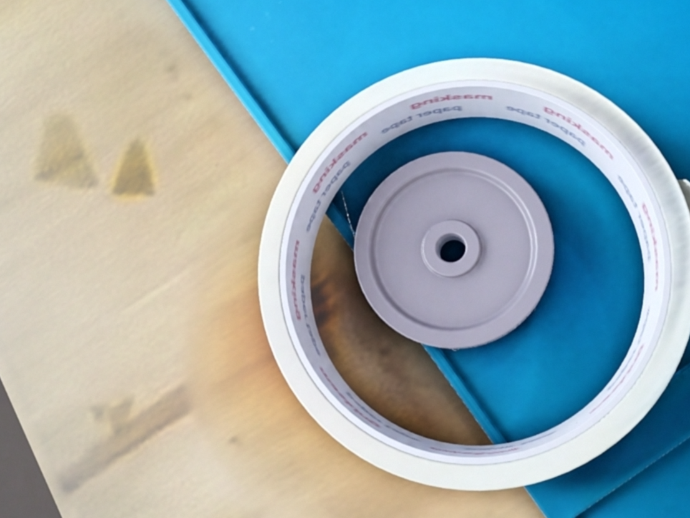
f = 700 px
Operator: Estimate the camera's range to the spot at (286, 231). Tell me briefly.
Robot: I'd say 165 mm.
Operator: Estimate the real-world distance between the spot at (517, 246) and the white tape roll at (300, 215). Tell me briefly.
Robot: 52 mm or so.
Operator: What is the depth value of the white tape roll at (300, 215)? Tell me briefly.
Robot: Depth: 168 mm.
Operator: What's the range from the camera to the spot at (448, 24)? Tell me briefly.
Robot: Looks like 189 mm.
